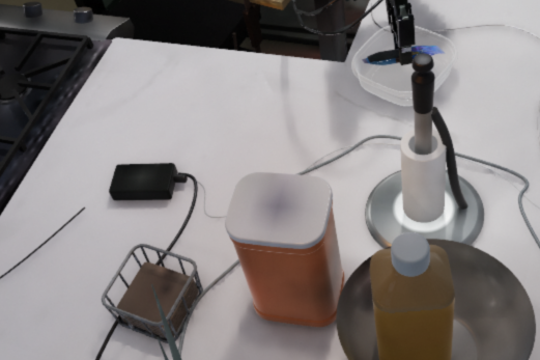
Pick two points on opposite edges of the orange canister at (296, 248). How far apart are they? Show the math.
True span ≈ 14.4 cm
Edges: (238, 257), (337, 242)
Span in the image = √((337 - 238)² + (257 - 242)²) = 100 px
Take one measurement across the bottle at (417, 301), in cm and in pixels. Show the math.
True span ≈ 9.6 cm
Edges: (373, 306), (454, 298)
Span in the image = √((454 - 373)² + (306 - 298)²) = 81 px
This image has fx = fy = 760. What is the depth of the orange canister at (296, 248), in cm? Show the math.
Depth = focal length · true span / span in the image = 760 · 14.4 / 100 = 109.4 cm
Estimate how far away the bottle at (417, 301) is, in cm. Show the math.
Depth = focal length · true span / span in the image = 760 · 9.6 / 81 = 90.1 cm
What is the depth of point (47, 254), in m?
1.298
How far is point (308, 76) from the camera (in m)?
1.449
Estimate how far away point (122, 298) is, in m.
1.169
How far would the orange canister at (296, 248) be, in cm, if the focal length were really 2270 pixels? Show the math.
Depth = focal length · true span / span in the image = 2270 · 14.4 / 100 = 326.9 cm
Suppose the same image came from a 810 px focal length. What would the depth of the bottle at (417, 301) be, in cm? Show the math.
Depth = focal length · true span / span in the image = 810 · 9.6 / 81 = 96.0 cm
